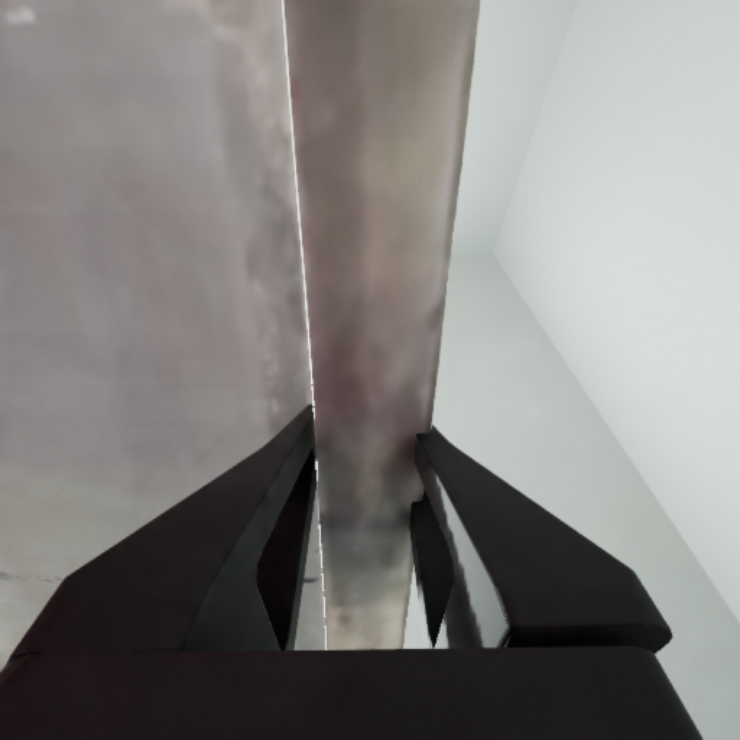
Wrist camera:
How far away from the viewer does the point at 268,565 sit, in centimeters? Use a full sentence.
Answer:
The depth of the point at 268,565 is 8.7 cm.
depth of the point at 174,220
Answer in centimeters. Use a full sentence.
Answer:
Measured from the camera, the point at 174,220 is 9.8 cm away.
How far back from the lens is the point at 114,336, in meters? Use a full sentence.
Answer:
From the viewpoint of this photo, the point at 114,336 is 0.114 m away.
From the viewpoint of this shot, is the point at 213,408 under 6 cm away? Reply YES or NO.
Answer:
NO
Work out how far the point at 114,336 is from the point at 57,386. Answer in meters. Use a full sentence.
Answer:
Measured point to point, the point at 114,336 and the point at 57,386 are 0.034 m apart.
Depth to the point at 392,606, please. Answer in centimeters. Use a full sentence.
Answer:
Looking through the camera, the point at 392,606 is about 11.9 cm away.
